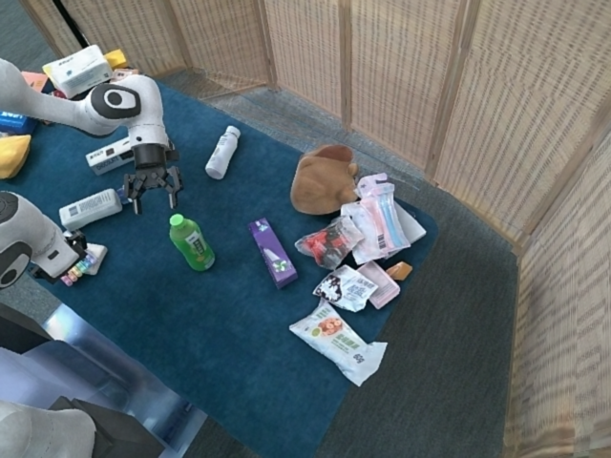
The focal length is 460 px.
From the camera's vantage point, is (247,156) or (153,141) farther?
(247,156)

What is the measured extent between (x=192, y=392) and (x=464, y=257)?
1326 mm

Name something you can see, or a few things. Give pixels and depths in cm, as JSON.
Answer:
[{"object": "long white box", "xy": [102, 165], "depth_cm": 134.9}, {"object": "purple box", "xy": [265, 235], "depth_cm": 118.2}, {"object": "white bottle", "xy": [100, 210], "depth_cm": 125.9}, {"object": "clear bag", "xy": [342, 232], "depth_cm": 110.2}]

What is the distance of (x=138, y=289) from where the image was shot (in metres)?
1.178

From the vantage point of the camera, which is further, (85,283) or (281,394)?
(85,283)

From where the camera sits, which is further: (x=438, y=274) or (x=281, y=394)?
(x=438, y=274)

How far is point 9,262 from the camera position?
0.806 meters

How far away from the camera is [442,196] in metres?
2.107

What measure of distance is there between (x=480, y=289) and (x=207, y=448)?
4.009 ft

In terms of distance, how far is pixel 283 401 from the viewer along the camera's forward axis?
101.6cm

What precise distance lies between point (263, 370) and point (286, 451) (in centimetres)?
17.6

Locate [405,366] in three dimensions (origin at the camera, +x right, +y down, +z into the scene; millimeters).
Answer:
(380, 526, 1758)

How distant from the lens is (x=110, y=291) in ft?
3.878

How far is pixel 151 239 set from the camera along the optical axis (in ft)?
4.091

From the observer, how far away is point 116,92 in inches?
42.06

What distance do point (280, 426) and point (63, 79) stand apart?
1240mm

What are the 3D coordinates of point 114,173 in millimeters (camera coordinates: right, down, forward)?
(-568, -166, 1368)

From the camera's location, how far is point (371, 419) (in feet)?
5.511
